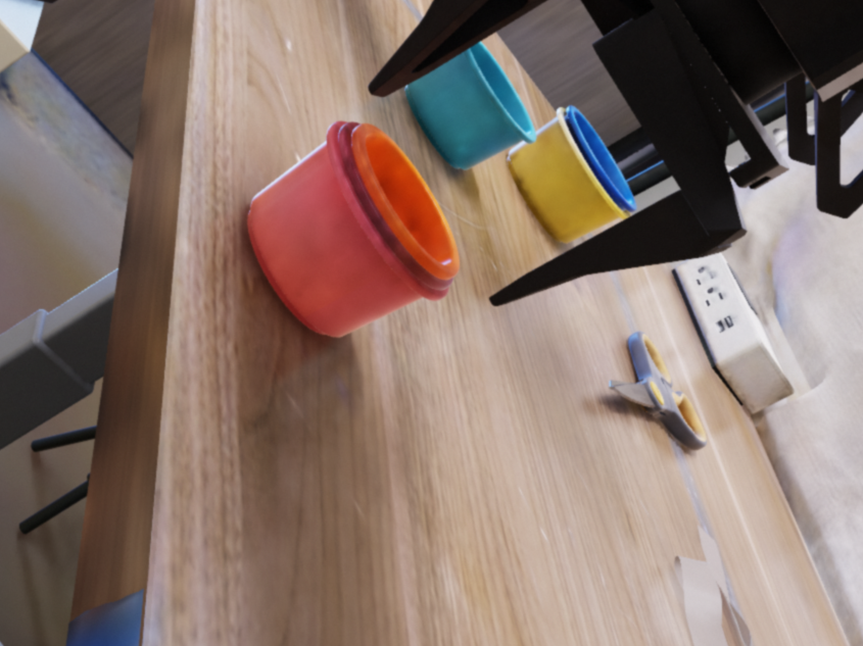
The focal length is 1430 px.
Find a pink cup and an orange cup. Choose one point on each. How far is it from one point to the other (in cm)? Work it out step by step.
Pink cup: at (329, 272), depth ≈ 45.8 cm
Orange cup: at (438, 256), depth ≈ 49.0 cm
Difference in the image plane ≈ 3.7 cm
Depth difference = 49.0 − 45.8 = 3.2 cm
Distance = √(difference in the image plane² + depth difference²) = √(3.7² + 3.2²) = 4.9 cm
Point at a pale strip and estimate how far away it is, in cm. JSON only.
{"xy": [708, 615], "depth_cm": 68.2}
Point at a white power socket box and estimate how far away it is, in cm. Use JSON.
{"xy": [758, 359], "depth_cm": 119.0}
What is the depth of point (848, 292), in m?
1.222
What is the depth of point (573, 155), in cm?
89.0
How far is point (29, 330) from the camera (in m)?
1.282
